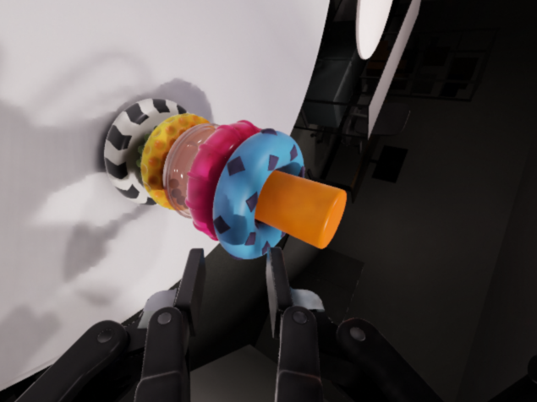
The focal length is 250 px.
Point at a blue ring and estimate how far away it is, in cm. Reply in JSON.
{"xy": [254, 161], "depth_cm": 14.3}
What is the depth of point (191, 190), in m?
0.160
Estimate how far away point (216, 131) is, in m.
0.166
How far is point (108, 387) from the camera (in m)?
0.087
